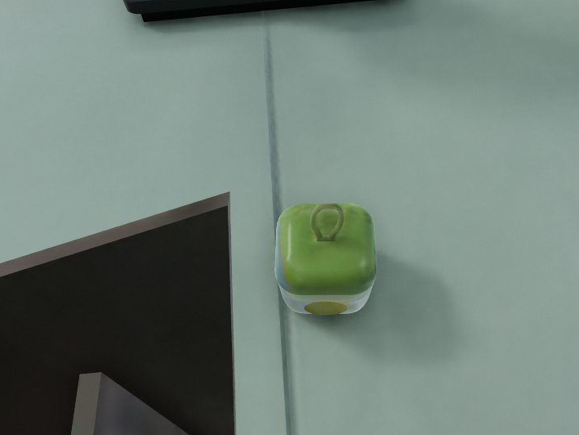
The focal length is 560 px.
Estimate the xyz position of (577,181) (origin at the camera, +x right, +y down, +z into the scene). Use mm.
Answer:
(161, -20, 313)

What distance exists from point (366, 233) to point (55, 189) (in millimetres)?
190

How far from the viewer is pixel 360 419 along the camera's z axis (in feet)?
0.86

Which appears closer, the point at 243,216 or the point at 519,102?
the point at 243,216

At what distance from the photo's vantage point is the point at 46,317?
79 mm

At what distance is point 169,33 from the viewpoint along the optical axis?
1.279 ft

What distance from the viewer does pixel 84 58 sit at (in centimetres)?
38.3

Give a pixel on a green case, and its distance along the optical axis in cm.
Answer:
(340, 250), 25.3 cm

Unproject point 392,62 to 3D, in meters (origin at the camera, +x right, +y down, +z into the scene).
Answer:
(0.067, -0.101, 0.364)

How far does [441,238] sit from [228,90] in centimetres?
16.4

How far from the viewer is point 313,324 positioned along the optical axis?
28.4cm

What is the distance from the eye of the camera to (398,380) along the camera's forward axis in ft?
0.88

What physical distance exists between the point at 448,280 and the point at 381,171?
0.07 m

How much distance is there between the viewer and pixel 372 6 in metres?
0.39

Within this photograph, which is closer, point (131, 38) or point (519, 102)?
point (519, 102)

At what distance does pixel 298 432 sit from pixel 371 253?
0.09 meters

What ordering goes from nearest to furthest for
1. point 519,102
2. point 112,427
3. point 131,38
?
point 112,427 < point 519,102 < point 131,38

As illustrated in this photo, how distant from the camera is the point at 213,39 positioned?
0.38 m
